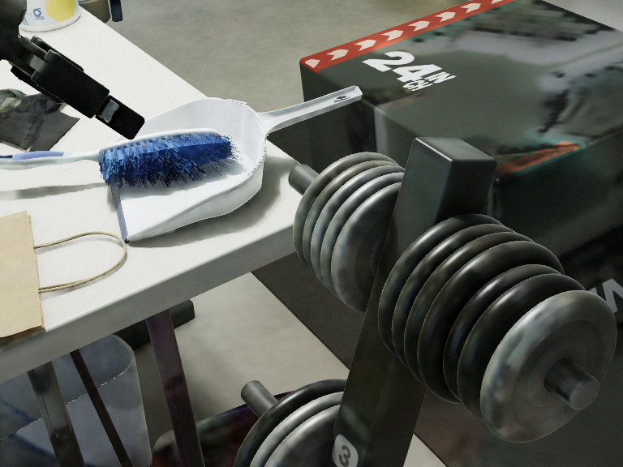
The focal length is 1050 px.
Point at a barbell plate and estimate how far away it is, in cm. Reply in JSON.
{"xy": [516, 400], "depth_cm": 73.3}
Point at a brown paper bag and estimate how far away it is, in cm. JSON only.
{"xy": [21, 284], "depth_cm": 116.5}
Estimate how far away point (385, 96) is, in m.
2.279
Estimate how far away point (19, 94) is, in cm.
153.7
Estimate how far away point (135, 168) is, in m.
1.284
